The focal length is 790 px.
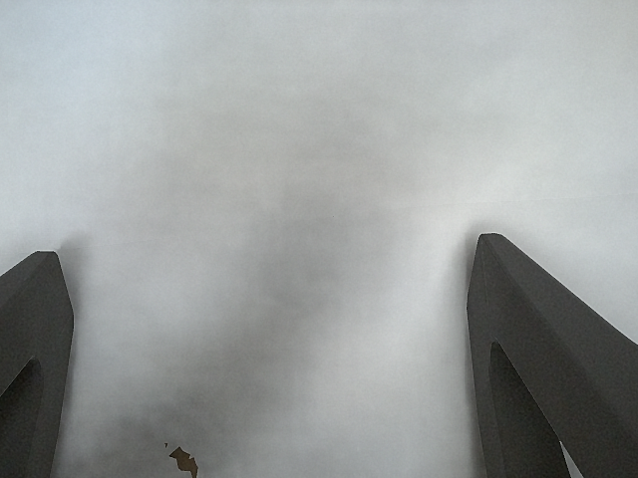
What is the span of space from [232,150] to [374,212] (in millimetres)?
24

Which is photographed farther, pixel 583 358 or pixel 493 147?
pixel 493 147

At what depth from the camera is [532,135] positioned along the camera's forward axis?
123 mm

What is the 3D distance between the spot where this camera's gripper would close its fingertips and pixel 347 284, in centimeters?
1.3

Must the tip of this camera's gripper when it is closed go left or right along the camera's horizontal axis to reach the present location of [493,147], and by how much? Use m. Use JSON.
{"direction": "right", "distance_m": 0.034}

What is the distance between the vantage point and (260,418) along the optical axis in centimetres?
11.6

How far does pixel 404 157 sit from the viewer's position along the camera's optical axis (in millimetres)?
122

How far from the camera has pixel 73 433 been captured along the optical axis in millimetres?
115

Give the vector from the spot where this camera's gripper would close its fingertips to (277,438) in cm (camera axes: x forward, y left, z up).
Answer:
(0.3, -0.1, -2.4)

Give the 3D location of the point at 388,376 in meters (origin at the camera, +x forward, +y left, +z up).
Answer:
(0.117, -0.010, -0.020)

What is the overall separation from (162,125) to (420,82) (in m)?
0.041

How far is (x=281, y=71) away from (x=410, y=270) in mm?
38

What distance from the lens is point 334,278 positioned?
11.8cm

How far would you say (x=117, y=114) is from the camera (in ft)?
0.400

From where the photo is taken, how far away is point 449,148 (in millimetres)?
122

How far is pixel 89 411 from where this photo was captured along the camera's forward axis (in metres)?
0.116

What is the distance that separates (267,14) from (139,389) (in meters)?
0.062

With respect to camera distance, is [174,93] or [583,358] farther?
[174,93]

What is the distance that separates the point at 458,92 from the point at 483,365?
0.045 meters

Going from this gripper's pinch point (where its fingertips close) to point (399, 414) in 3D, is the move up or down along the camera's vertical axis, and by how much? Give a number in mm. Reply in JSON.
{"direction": "down", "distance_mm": 21}

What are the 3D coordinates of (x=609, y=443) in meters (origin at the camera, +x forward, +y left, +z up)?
(0.066, -0.024, -0.017)

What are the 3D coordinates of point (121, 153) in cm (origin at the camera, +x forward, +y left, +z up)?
(12.1, 3.0, 1.3)

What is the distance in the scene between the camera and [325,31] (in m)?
0.128

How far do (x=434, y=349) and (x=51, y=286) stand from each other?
0.055 metres
